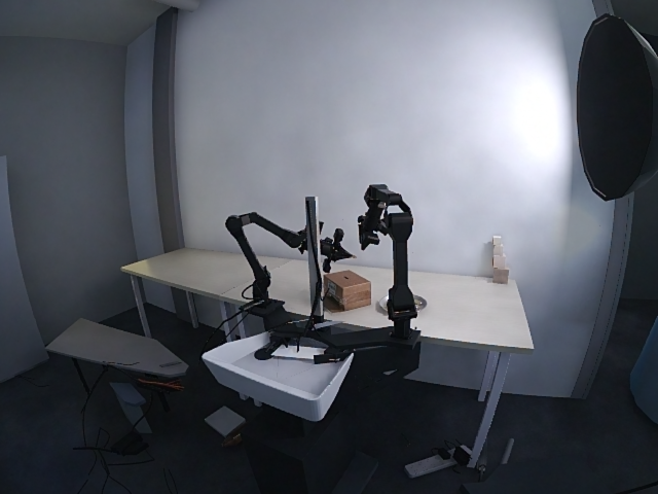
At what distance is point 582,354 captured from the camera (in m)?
1.301

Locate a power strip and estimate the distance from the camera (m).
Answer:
(449,455), 1.145 m

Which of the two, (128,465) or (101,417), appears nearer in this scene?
(128,465)

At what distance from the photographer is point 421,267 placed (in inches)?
66.01

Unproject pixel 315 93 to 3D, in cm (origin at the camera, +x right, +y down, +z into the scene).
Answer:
(-8.4, -92.8, 172.1)

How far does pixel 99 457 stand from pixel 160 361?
715 mm

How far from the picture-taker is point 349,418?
1098mm

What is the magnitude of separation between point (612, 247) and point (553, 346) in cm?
64.2

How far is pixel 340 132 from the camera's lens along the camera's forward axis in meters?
1.710

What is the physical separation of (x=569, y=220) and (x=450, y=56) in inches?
40.81

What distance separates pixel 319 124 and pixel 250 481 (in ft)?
6.280

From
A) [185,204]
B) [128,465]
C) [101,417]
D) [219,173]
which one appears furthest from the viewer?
[185,204]

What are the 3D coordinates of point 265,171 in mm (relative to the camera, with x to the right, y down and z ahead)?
(-424, -507, 2016)

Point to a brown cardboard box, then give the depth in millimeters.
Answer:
(345, 283), 1276 millimeters

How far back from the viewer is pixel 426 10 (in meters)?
1.296

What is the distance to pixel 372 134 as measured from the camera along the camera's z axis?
1.628 metres

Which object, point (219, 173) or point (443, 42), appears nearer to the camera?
point (443, 42)

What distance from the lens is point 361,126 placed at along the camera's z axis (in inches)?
64.78

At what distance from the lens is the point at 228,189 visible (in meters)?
2.211
